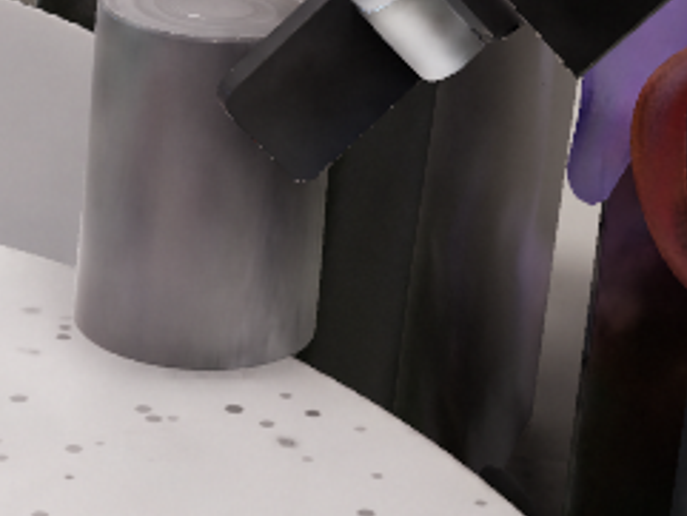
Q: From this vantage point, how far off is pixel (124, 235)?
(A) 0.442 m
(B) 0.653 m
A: (A) 0.442 m
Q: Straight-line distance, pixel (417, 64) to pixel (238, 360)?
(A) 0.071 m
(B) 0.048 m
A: (A) 0.071 m
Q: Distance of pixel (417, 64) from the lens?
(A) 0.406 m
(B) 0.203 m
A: (A) 0.406 m
